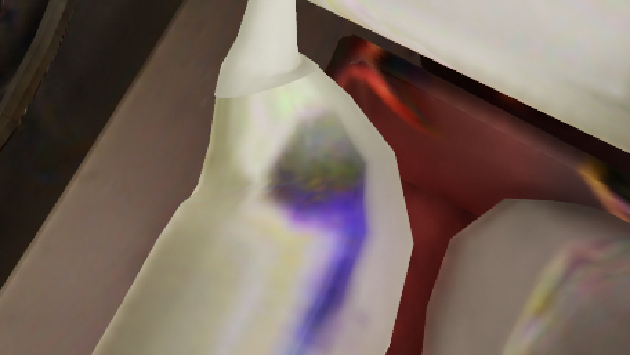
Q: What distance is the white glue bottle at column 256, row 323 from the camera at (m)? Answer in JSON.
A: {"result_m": 0.322}
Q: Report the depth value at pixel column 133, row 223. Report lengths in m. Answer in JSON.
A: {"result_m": 0.415}
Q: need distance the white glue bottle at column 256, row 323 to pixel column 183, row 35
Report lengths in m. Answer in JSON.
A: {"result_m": 0.128}
